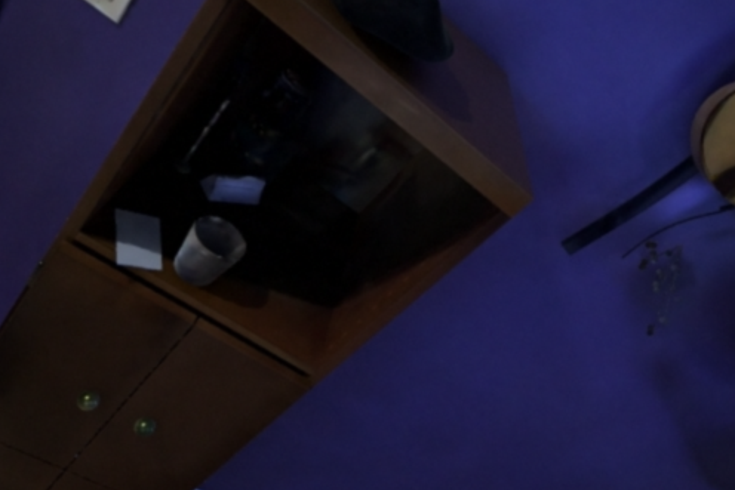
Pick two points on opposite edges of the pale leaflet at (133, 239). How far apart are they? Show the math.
Actual span ≈ 5.1 cm
Opposite edges: (115, 239), (159, 239)
Apparent span = 159 − 115 = 44 px
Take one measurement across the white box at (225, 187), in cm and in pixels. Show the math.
Actual span ≈ 8.9 cm
Opposite edges: (201, 186), (262, 191)
Apparent span = √((262 − 201)² + (191 − 186)²) = 61 px
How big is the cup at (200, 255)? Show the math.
Actual span ≈ 8.7 cm
Opposite edges: (180, 276), (232, 225)
Apparent span = √((232 − 180)² + (276 − 225)²) = 73 px
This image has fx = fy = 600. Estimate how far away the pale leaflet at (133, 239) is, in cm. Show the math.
Distance = focal length × actual span / apparent span = 600 × 5.1 / 44 = 69.5 cm
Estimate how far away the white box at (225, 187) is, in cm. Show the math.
Distance = focal length × actual span / apparent span = 600 × 8.9 / 61 = 87.5 cm
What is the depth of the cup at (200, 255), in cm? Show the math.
Distance = focal length × actual span / apparent span = 600 × 8.7 / 73 = 71.5 cm
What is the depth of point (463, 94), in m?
0.69
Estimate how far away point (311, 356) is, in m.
0.80
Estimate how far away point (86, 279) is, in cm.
68.7
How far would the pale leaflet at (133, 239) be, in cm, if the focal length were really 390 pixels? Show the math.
Distance = focal length × actual span / apparent span = 390 × 5.1 / 44 = 45.2 cm
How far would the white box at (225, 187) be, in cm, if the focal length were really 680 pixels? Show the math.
Distance = focal length × actual span / apparent span = 680 × 8.9 / 61 = 99.2 cm
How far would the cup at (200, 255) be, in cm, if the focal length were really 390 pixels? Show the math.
Distance = focal length × actual span / apparent span = 390 × 8.7 / 73 = 46.5 cm
